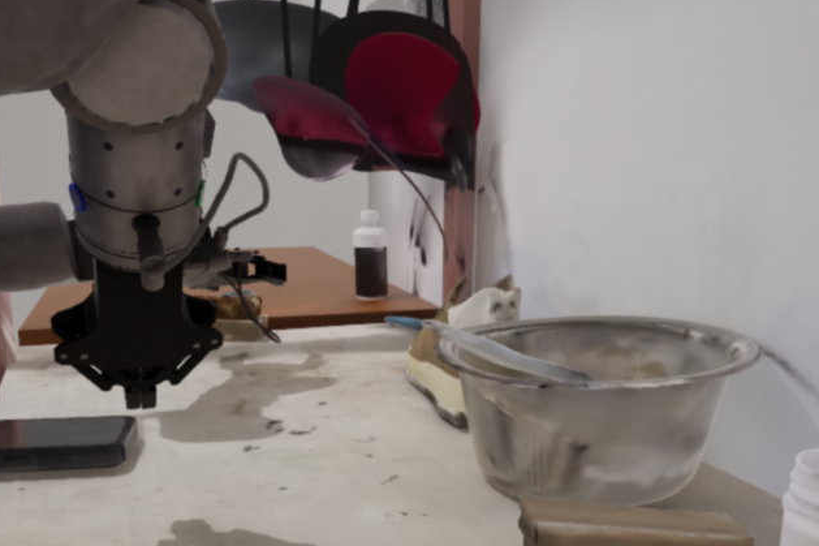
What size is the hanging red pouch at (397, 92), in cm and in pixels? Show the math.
True size ≈ 12.6 cm
Edge pixels: (387, 144), (410, 33)
Apparent size = √((410 - 387)² + (144 - 33)²) = 113 px
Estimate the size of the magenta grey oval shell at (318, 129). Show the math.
True size ≈ 11.4 cm
Edge pixels: (296, 79), (340, 175)
Apparent size = √((340 - 296)² + (175 - 79)²) = 106 px
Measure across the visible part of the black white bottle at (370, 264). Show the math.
True size ≈ 13.0 cm
Edge pixels: (370, 211), (370, 299)
Apparent size = 299 - 211 = 88 px
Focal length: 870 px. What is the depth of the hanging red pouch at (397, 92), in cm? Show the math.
Distance = focal length · true size / apparent size = 870 · 12.6 / 113 = 97.0 cm
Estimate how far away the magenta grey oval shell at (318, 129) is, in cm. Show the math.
Distance = focal length · true size / apparent size = 870 · 11.4 / 106 = 93.6 cm
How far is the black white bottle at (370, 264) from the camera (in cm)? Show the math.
Distance = focal length · true size / apparent size = 870 · 13.0 / 88 = 128.5 cm
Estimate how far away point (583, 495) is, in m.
0.54
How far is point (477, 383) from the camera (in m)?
0.56
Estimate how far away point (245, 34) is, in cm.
97.0
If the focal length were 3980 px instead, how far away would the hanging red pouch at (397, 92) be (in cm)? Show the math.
Distance = focal length · true size / apparent size = 3980 · 12.6 / 113 = 443.8 cm
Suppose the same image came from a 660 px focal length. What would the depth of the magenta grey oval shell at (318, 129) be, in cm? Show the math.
Distance = focal length · true size / apparent size = 660 · 11.4 / 106 = 71.0 cm
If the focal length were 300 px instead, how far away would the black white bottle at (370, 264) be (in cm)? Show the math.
Distance = focal length · true size / apparent size = 300 · 13.0 / 88 = 44.3 cm
